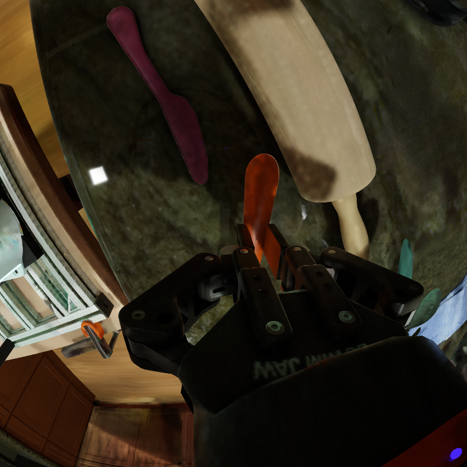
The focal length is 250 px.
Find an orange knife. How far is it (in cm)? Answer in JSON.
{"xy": [262, 174], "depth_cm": 14.9}
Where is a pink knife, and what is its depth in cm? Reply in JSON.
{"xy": [179, 117], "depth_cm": 18.4}
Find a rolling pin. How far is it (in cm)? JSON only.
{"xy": [312, 138], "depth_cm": 13.6}
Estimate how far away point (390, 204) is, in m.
0.212
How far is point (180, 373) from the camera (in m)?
0.061
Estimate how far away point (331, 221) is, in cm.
21.6
